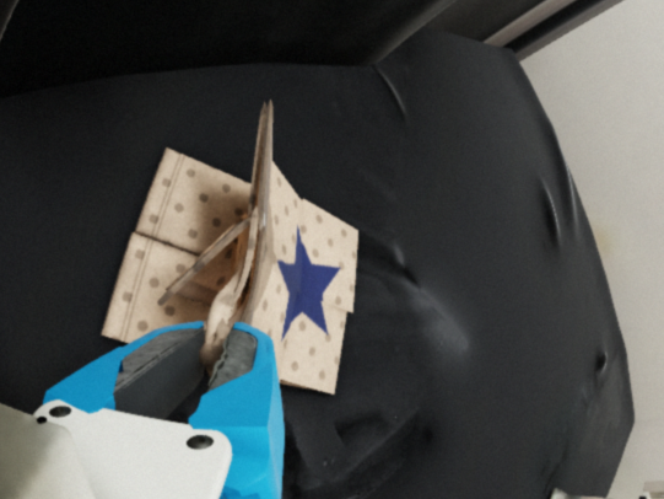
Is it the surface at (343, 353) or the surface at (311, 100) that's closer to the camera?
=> the surface at (343, 353)
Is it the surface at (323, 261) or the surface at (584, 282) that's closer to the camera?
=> the surface at (323, 261)
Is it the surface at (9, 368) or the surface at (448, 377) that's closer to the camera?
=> the surface at (9, 368)
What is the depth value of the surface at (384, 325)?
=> 43.8 cm
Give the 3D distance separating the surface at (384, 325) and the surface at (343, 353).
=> 6.7 cm
